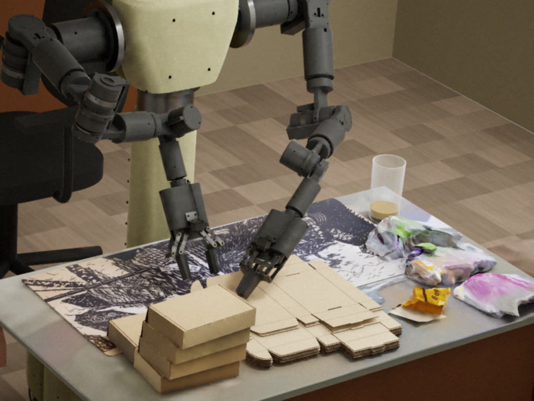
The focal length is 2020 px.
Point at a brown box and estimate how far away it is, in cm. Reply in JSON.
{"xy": [179, 321], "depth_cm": 406.4}
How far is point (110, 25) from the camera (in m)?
4.581
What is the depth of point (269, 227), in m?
4.486
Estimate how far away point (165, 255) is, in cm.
450.2
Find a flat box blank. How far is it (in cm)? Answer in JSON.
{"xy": [296, 341], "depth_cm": 431.0}
